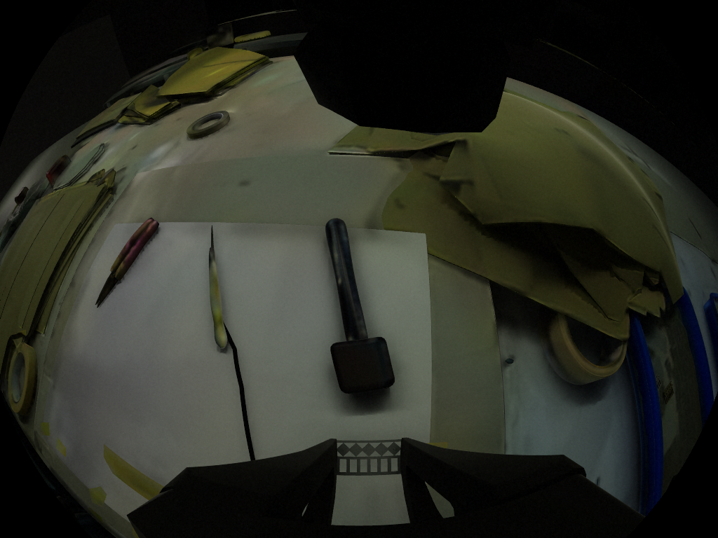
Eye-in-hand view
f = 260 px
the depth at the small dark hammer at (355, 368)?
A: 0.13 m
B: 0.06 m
A: 0.13 m
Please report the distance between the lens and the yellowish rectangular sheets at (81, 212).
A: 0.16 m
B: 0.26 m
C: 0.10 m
B: 0.26 m
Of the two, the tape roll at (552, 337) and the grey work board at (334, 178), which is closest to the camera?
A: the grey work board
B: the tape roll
B: the tape roll
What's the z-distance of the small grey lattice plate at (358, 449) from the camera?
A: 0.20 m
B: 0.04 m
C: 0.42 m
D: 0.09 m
D: 0.09 m
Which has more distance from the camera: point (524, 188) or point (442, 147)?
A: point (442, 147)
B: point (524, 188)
A: point (442, 147)
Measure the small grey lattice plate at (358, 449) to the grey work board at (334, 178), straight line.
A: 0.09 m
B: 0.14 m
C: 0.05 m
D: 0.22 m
D: 0.22 m
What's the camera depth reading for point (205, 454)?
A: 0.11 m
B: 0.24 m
A: 0.11 m
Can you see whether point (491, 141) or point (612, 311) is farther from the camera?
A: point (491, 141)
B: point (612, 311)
A: point (491, 141)
